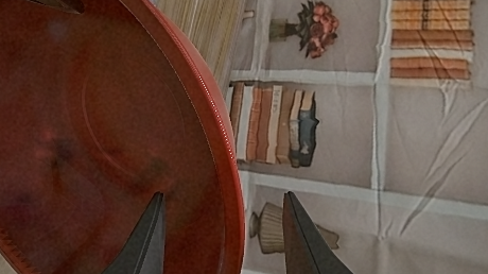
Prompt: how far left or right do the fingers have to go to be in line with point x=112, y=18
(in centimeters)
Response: Left by 4.7 cm.

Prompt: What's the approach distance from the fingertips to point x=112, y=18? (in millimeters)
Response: 62 mm.

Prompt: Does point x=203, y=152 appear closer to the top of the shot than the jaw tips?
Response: Yep.

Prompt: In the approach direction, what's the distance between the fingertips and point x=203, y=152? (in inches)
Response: 1.7 in.

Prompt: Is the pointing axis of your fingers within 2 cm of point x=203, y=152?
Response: Yep.

